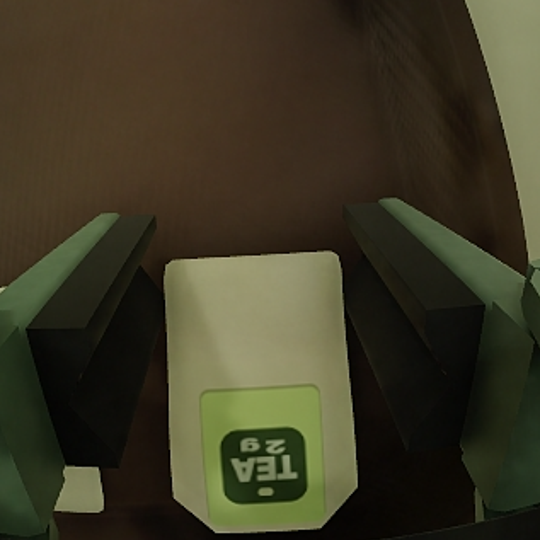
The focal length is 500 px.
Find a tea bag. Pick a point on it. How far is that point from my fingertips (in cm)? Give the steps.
Where the fingertips would meet: pixel (251, 257), depth: about 10.3 cm
Tea bag: pixel (249, 433), depth: about 9.9 cm
Ahead = object depth - fingertip depth = 9.9 - 10.3 = -0.4 cm
Right of the fingertips: about 0.0 cm
Down from the fingertips: about 3.7 cm
Distance = sqrt(ahead^2 + right^2 + down^2) = sqrt((-0.4)^2 + 0.0^2 + 3.7^2) = 3.7 cm
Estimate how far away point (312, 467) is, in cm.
9.8
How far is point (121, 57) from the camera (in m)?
0.128
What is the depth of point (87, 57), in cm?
12.9
